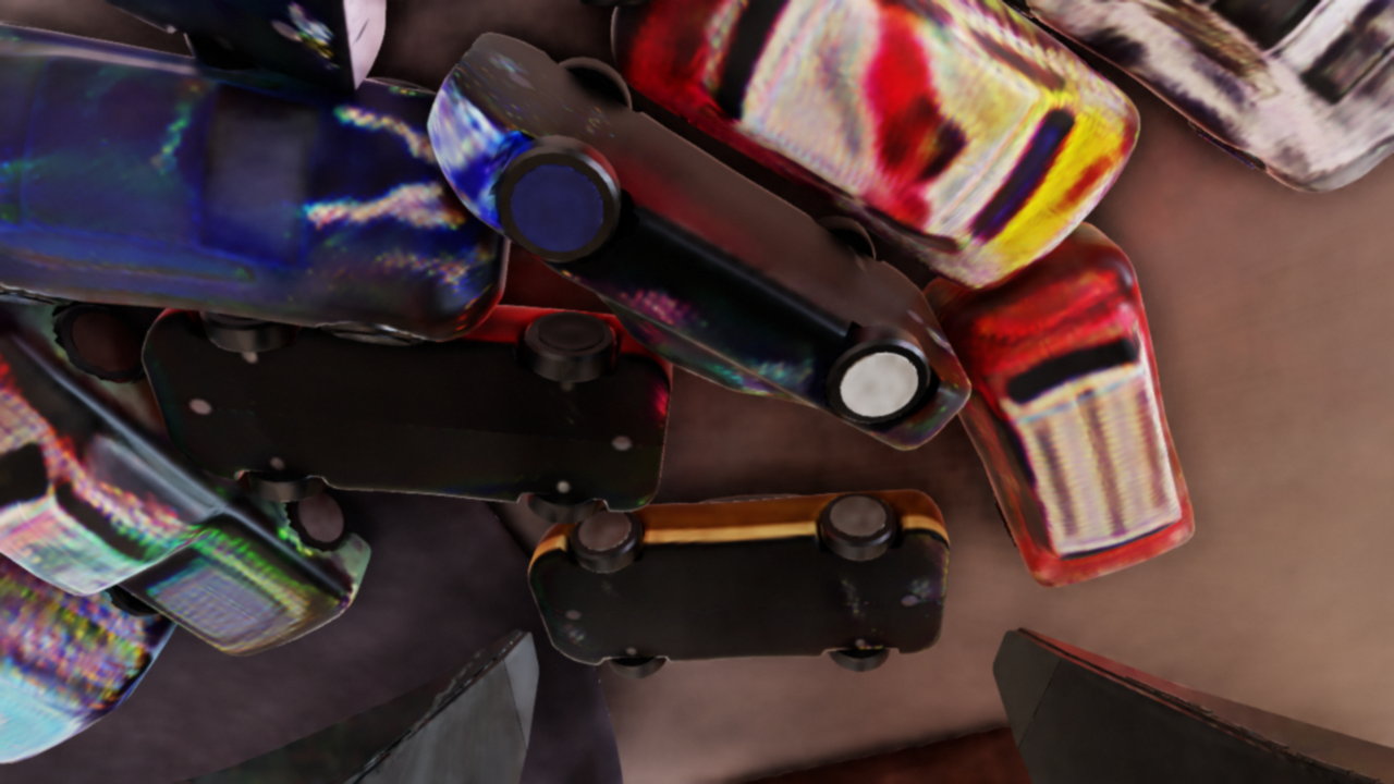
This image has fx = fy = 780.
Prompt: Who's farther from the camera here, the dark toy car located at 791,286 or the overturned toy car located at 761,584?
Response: The overturned toy car is more distant.

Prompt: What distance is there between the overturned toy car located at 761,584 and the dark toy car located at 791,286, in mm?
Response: The distance is about 63 mm.

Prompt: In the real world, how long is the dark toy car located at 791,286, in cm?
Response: close to 6.4 cm

